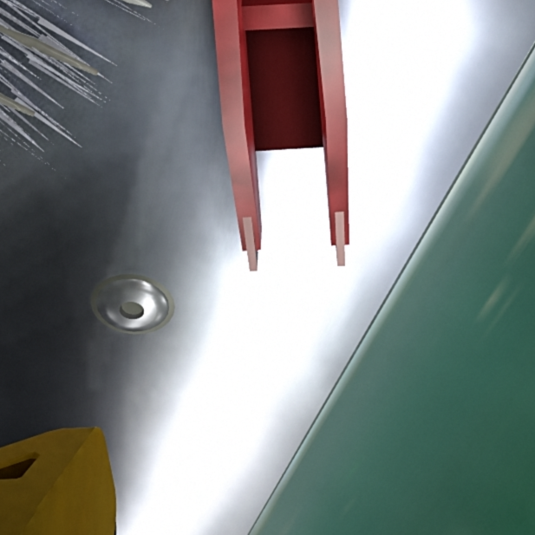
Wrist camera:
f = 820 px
pixel [438, 340] side-to-side offset from the jaws: Right: 3 cm.
required lateral move for pixel [56, 41]: Left.
pixel [56, 41] axial distance ahead of gripper: 6 cm.
remaining fingertip advance to pixel [438, 340]: 11 cm.
wrist-cam vertical offset from the gripper's centerline to pixel [56, 41]: Up: 3 cm.
